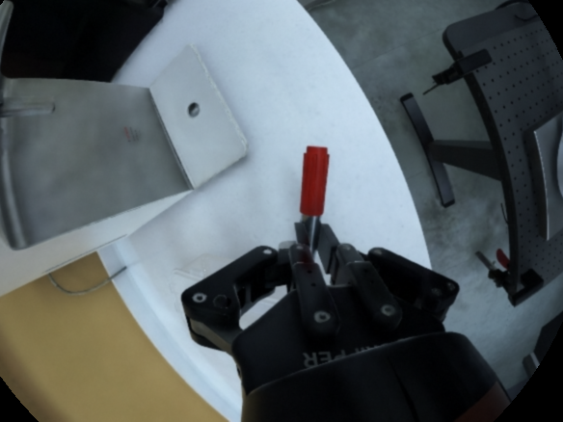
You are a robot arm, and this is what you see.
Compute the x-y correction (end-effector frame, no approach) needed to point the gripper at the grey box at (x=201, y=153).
Left by 117 millimetres and up by 51 millimetres.
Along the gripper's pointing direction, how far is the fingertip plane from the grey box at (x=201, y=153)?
119 millimetres.
